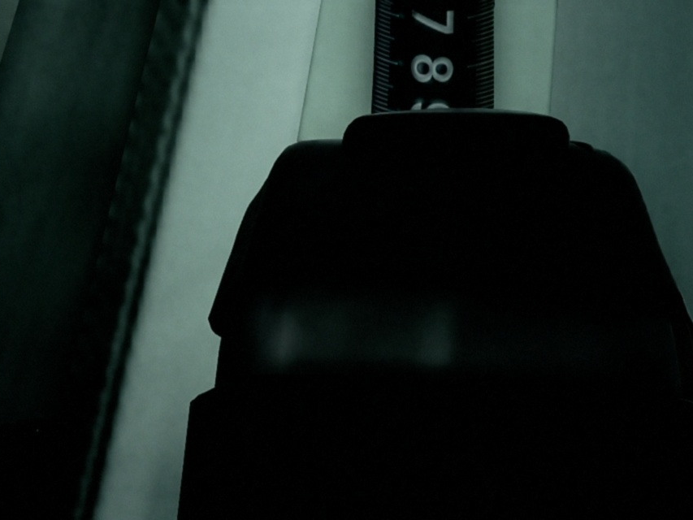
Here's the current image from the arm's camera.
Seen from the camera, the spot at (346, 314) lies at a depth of 0.07 m.
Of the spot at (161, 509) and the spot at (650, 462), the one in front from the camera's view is the spot at (650, 462).
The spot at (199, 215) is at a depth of 0.16 m.
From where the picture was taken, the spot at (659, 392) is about 0.07 m away.
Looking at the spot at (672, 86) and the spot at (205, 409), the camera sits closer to the spot at (205, 409).
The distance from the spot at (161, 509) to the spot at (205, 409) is 0.08 m.
